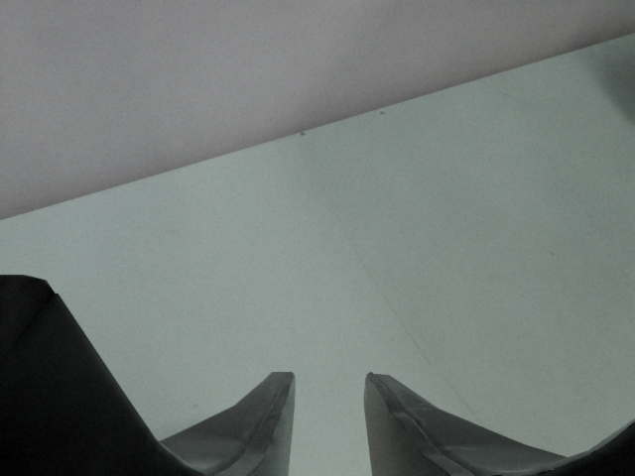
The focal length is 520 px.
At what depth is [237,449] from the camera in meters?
0.06

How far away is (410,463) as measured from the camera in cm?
7.2

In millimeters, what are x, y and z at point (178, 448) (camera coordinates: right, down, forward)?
(-16, 25, 61)

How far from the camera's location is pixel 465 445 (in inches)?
2.58

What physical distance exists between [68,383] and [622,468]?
0.03 meters

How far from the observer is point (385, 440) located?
9.5 cm

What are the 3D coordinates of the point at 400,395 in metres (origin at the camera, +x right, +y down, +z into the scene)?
(0.016, 0.030, 0.099)

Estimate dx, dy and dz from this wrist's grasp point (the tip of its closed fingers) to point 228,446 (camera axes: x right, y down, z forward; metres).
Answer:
(-0.013, -0.006, -0.060)

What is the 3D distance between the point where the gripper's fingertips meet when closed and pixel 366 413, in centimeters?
1.4

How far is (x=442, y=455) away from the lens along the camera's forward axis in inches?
2.48

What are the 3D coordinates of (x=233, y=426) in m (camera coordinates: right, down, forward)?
(-0.012, 0.027, 0.074)

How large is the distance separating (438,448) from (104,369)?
54 millimetres

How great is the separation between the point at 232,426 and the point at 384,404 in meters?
0.03

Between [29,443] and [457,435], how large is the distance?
6.4 centimetres

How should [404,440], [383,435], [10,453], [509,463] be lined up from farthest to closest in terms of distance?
[383,435] > [404,440] > [509,463] > [10,453]

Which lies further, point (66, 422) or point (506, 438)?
point (506, 438)

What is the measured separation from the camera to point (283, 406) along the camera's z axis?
90 mm

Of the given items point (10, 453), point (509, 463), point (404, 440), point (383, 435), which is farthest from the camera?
point (383, 435)

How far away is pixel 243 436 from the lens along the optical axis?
0.226ft

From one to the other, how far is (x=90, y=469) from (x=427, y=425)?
6.3 centimetres

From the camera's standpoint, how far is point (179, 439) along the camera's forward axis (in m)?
0.07

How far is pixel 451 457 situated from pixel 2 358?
0.182 ft

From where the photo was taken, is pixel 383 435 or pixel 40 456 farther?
pixel 383 435

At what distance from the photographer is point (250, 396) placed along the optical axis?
0.10 metres
